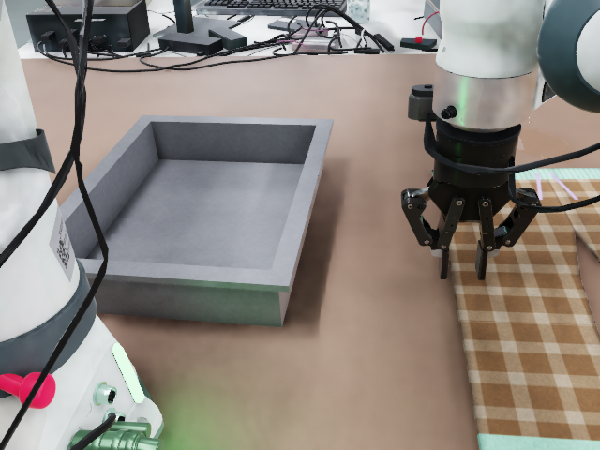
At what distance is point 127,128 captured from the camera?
105.2 centimetres

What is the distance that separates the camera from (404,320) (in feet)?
2.041

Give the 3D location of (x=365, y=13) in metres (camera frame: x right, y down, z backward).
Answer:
(0.166, -0.539, -1.523)

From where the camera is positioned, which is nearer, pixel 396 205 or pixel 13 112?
pixel 13 112

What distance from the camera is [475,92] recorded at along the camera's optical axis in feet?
1.645

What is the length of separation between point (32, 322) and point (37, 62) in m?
1.162

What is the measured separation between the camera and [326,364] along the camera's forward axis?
57.7cm

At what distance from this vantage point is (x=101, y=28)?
1.418 metres

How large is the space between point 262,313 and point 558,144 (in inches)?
22.75

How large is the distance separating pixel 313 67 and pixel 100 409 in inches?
37.54

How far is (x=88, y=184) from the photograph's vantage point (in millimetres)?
751

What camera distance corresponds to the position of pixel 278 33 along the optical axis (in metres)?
1.509

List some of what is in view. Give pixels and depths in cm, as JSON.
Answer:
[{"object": "tub", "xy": [180, 237], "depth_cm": 75.8}]

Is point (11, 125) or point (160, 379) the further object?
point (160, 379)

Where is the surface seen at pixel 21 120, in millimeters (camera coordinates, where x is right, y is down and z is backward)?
(-183, -69, -392)

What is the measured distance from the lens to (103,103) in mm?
1155

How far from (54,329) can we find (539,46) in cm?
38.6

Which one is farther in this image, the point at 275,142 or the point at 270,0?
the point at 270,0
